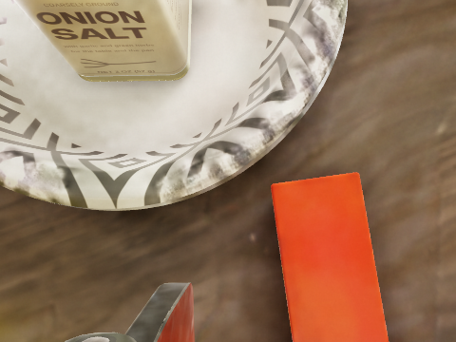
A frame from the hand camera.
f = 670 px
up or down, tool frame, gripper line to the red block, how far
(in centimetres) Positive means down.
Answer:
-0.8
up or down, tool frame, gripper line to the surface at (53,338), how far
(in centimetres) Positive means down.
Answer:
3.4
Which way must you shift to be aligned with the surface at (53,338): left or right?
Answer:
left
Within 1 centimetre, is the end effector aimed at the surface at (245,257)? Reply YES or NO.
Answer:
NO
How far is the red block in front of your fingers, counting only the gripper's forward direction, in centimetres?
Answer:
6.7
